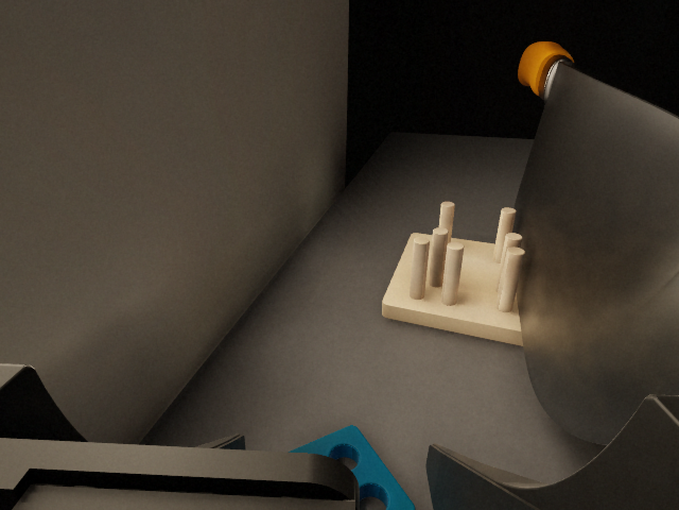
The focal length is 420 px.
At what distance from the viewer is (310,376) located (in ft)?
0.724

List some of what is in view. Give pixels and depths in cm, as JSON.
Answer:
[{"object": "wooden peg stand", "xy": [445, 288], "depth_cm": 25.3}]

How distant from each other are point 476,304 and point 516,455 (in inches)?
3.78

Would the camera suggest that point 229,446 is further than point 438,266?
No

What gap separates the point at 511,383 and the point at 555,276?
66mm

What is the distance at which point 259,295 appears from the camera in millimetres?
287

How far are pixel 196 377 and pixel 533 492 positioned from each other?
0.182 m

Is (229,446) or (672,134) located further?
(229,446)

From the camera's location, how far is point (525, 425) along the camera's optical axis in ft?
0.633

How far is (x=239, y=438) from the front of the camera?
14.3 centimetres

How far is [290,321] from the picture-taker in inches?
10.33

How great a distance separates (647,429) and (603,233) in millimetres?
105

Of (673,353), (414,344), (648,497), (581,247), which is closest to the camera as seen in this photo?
(648,497)

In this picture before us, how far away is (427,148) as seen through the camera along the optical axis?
0.629m

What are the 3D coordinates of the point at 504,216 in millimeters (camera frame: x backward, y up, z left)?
(-285, 26, -111)

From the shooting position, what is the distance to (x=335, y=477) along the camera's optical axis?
3.9 centimetres

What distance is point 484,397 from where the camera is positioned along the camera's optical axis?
0.680ft

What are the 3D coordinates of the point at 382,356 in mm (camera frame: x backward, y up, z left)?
(-234, -56, -24)
